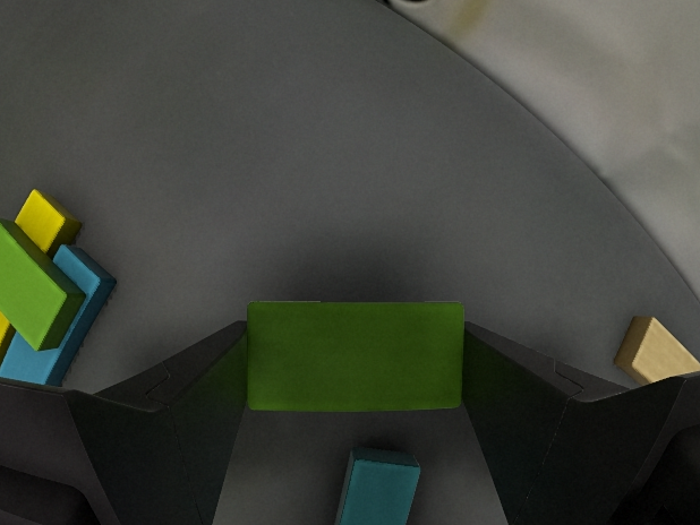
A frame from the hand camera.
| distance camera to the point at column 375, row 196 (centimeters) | 16.2 |
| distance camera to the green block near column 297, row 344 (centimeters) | 9.7 |
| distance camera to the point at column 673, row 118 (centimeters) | 12.3 |
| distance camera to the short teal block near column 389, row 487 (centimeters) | 13.7 |
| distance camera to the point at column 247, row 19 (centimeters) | 16.7 |
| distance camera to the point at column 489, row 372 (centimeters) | 8.6 |
